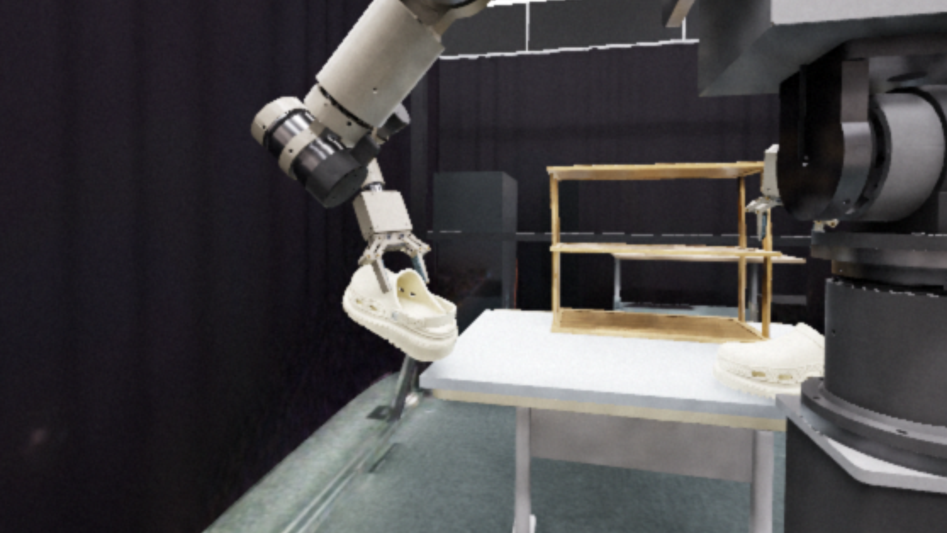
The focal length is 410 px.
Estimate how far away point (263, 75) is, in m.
1.360
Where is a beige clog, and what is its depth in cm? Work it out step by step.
Pixel: (430, 336)
Edges: (387, 339), (424, 280)
Span in the image = sqrt((424 - 387)^2 + (339 - 280)^2) = 70 px
True span ≈ 11.9 cm
Depth = focal length * true span / span in the image = 410 * 11.9 / 70 = 69.7 cm
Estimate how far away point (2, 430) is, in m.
0.747
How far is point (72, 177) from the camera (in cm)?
84.1
